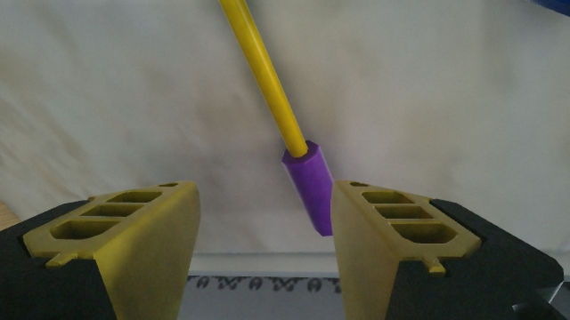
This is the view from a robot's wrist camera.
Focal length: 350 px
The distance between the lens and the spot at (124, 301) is 7.1 centimetres.
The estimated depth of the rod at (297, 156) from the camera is 16.2 centimetres.
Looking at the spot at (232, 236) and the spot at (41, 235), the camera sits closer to the spot at (41, 235).
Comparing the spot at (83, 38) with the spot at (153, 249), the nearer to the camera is the spot at (153, 249).
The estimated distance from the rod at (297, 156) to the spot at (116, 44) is 9.5 centimetres.
